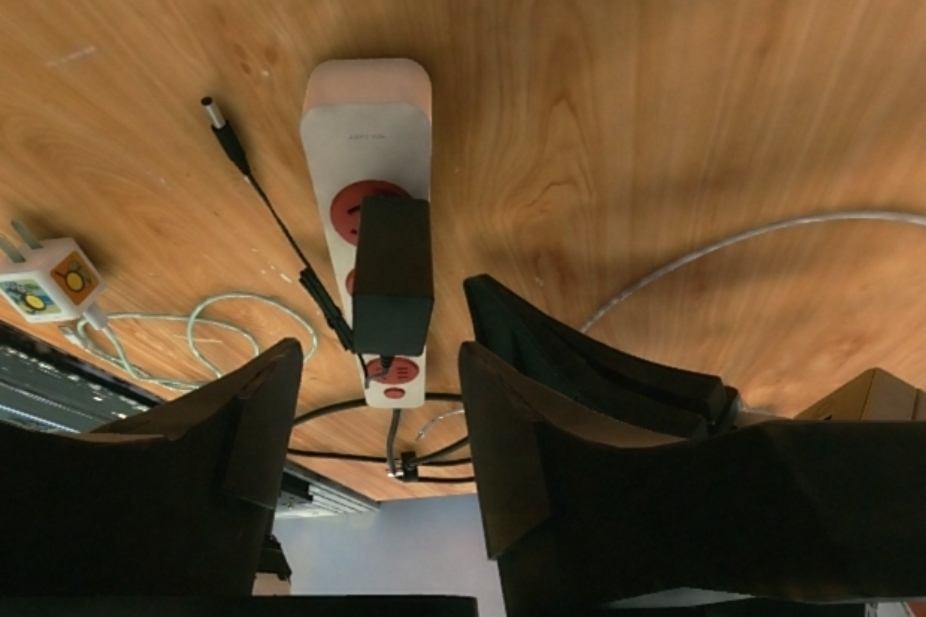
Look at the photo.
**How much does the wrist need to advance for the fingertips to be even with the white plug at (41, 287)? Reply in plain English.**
6.1 cm.

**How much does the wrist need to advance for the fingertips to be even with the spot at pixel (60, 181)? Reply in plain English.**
9.4 cm.

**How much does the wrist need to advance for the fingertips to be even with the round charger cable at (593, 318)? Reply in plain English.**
8.7 cm.

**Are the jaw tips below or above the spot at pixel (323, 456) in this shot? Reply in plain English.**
In the shot, the jaw tips are above the spot at pixel (323, 456).

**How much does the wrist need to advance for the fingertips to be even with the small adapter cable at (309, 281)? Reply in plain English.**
6.8 cm.

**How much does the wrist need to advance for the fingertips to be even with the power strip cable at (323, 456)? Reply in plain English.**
9.9 cm.

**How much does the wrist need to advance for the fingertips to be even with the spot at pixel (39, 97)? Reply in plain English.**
9.2 cm.

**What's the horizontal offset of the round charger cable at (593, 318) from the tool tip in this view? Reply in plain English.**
It comes to 13.4 cm to the right.

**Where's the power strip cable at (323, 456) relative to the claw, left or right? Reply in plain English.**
Hmm, left.

